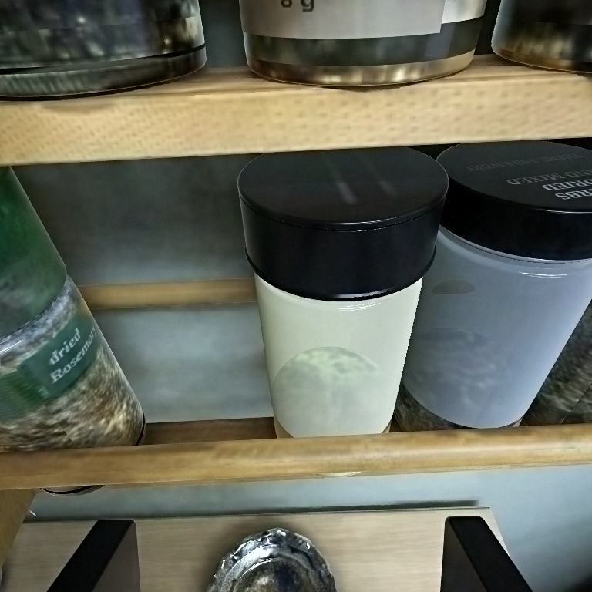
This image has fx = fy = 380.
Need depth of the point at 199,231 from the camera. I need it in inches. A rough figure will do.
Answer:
6 inches, roughly.
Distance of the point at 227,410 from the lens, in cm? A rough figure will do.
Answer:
24 centimeters from the camera.
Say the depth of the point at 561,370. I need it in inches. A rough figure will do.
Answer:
The camera is 5 inches from the point at 561,370.
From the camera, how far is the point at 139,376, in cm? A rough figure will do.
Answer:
Depth: 21 centimeters.
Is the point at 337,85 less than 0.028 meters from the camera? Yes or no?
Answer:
no
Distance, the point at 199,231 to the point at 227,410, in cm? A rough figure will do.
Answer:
Best guess: 13 centimeters.
